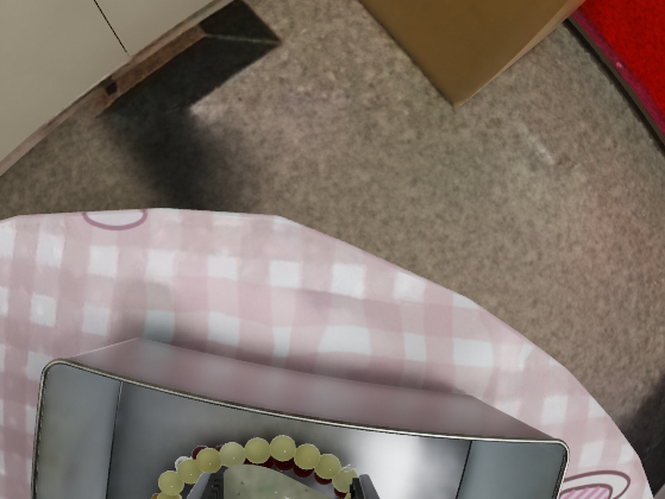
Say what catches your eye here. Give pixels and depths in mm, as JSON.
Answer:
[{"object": "pale yellow bead bracelet", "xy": [170, 479], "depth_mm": 152}]

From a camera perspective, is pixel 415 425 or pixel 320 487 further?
pixel 320 487

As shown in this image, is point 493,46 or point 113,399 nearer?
point 113,399

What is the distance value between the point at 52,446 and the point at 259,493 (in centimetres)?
6.6

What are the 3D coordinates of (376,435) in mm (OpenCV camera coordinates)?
(18, 74, 178)

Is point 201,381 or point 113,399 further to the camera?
point 113,399

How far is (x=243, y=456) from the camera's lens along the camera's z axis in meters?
0.157

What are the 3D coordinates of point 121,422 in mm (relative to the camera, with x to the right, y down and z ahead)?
(-82, 71, 168)

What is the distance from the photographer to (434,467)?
0.179 m

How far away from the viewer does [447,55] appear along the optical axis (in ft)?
2.745

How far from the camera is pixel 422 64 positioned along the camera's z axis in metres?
0.929

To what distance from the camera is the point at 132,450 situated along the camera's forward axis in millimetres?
168

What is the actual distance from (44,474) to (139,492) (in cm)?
6.9

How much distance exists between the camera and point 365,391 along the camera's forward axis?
0.522 ft

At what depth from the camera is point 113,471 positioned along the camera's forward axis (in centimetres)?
16.6

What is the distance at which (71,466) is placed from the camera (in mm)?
127

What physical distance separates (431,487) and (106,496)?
0.134 meters
